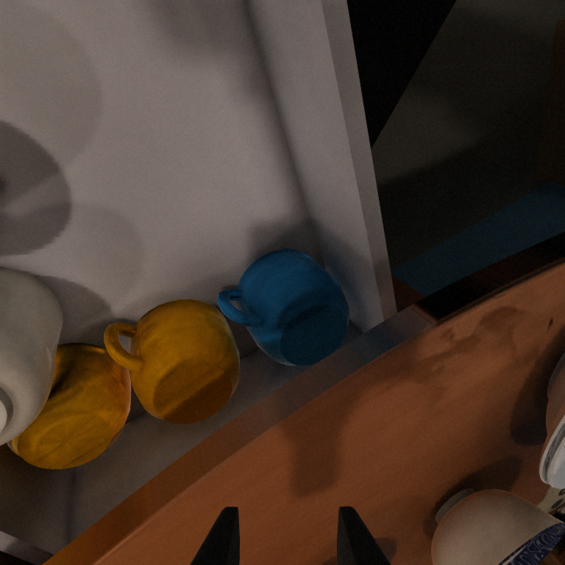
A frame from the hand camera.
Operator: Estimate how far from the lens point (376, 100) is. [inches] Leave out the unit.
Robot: 27.0
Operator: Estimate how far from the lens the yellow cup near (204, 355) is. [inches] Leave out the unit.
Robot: 10.2
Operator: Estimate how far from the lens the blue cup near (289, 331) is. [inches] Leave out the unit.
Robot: 10.5
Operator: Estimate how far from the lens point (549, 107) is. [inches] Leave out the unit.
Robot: 47.1
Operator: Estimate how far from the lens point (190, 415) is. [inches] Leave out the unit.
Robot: 10.8
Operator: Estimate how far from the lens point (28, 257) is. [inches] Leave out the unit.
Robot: 9.5
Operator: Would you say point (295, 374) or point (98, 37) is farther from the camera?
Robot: point (295, 374)
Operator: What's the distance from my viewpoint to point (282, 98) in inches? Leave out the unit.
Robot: 9.5
